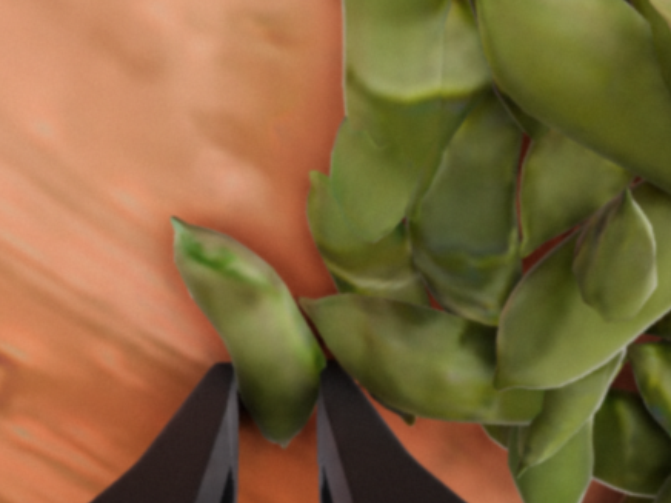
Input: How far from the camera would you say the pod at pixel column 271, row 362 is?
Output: 103 millimetres.
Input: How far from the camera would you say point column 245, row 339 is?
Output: 103 millimetres.
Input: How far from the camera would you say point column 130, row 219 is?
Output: 109 millimetres.
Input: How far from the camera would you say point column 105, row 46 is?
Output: 102 millimetres.
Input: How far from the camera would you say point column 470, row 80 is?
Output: 94 millimetres.
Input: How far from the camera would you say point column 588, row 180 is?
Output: 93 millimetres.
